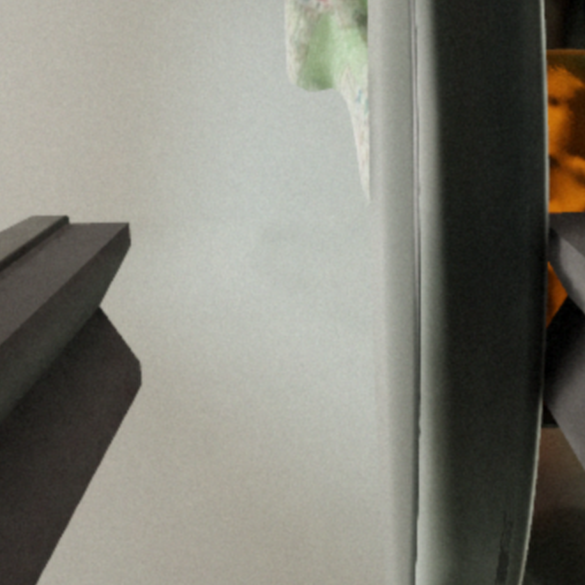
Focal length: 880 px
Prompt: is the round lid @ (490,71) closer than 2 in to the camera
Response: No.

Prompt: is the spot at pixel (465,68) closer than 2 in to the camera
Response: No.

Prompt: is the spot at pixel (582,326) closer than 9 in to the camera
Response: Yes.

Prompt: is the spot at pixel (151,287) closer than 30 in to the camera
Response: No.

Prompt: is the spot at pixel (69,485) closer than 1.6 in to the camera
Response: No.

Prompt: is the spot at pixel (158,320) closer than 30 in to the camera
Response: No.

